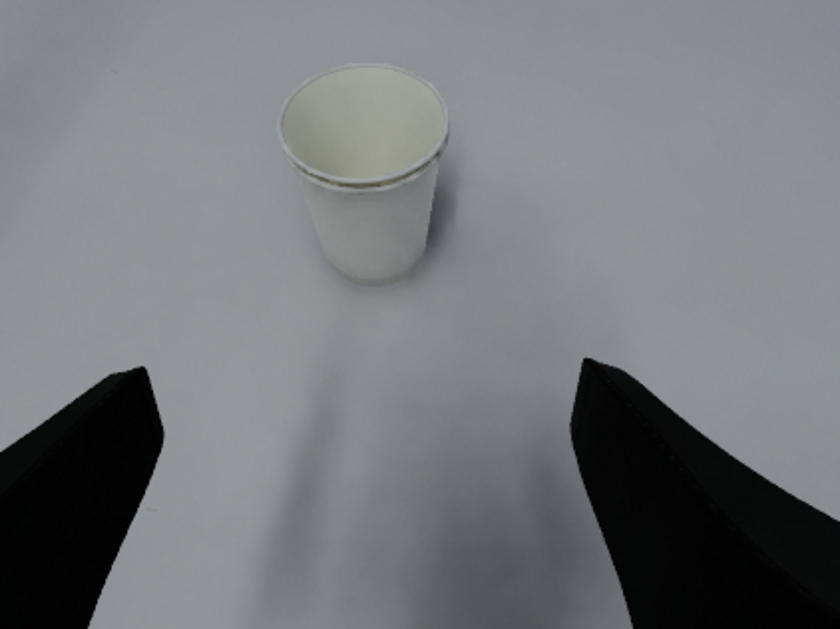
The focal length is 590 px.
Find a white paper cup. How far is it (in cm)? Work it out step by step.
Location: (399, 132)
Edge pixels: (338, 65), (420, 260)
Size in the image = sqrt((420 - 338)**2 + (260 - 65)**2) = 212 px
True size ~ 9.9 cm
Distance from the camera = focal length * true size / size in the image = 590 * 9.9 / 212 = 27.6 cm
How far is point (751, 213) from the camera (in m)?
0.329
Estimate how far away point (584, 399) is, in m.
0.121
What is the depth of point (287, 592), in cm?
23.5
